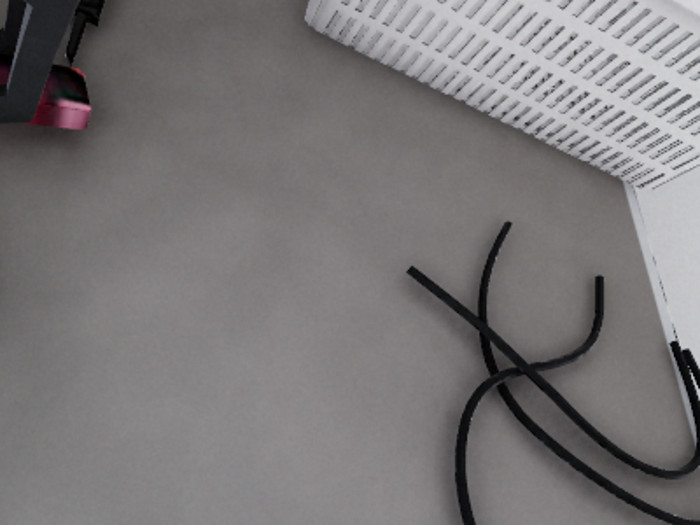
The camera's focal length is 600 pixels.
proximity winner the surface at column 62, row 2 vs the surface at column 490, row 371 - The surface at column 62, row 2
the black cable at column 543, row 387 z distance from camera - 240 millimeters
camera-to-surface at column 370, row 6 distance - 301 millimeters
